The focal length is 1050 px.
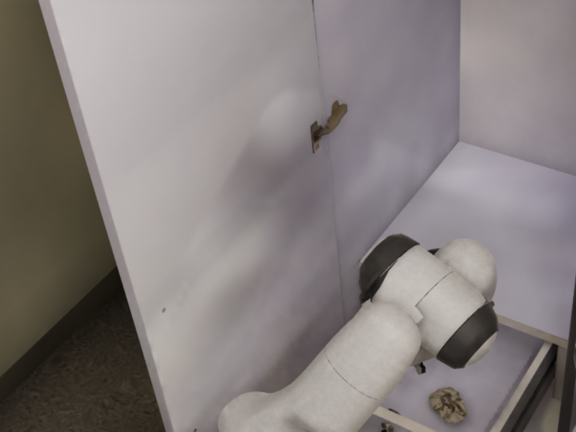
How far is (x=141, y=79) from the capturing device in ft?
4.838

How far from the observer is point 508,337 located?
230.6 cm

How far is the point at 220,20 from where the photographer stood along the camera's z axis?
5.200 ft

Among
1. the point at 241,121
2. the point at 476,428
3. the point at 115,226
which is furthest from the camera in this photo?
the point at 476,428

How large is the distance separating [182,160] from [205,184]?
0.272 ft

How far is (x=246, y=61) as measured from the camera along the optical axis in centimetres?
167.5

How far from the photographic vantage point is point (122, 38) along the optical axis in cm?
141.6

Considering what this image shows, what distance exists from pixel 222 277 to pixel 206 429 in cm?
32.0

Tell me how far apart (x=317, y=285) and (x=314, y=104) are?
42.2cm

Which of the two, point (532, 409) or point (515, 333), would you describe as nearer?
point (532, 409)

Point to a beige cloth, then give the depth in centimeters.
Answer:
(449, 411), 213.6 centimeters

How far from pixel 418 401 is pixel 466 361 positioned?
78.3 centimetres

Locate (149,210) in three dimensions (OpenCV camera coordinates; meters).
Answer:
(-0.209, -0.008, 1.587)

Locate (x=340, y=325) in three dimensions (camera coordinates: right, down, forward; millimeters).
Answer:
(116, 242, 2302)

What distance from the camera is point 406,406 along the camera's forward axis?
7.193 feet

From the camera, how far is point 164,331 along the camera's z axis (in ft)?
5.662

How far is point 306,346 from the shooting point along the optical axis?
7.191 ft

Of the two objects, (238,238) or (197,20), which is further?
(238,238)
